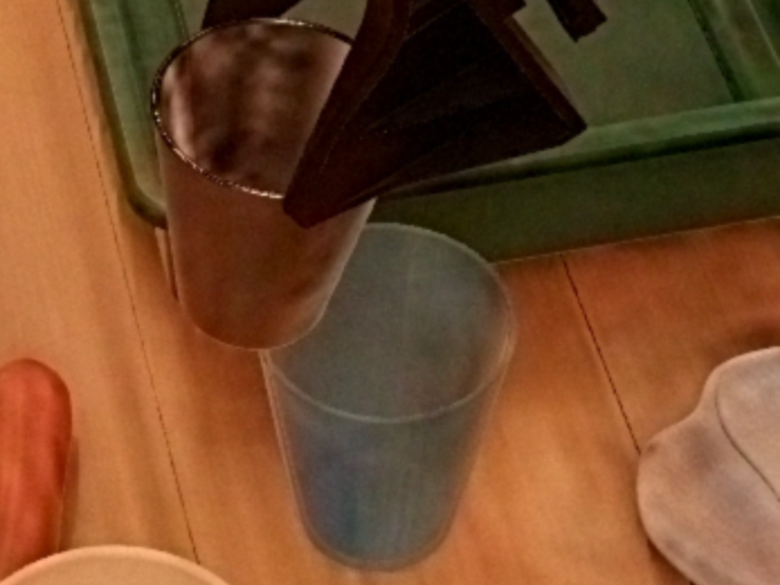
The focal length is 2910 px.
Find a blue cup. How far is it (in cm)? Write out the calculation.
Location: (351, 385)
Edges: (318, 548), (429, 229)
Apparent span = √((429 − 318)² + (548 − 229)²) = 338 px
Physical span ≈ 11.0 cm
Distance = focal length × physical span ÷ apparent span = 2910 × 11.0 ÷ 338 = 94.7 cm
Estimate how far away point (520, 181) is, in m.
0.977
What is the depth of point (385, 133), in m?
0.740
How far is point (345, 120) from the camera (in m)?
0.729
